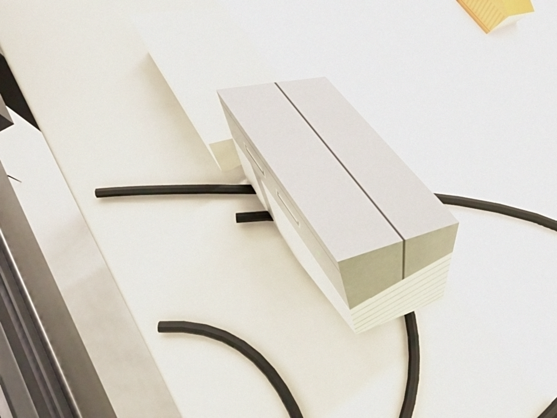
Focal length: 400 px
- depth at the surface at x=394, y=227: 107 mm
- the cables located at x=109, y=190 camera distance: 194 mm
- depth order the surface at x=404, y=170 vs the surface at x=264, y=212 - farther: the surface at x=264, y=212
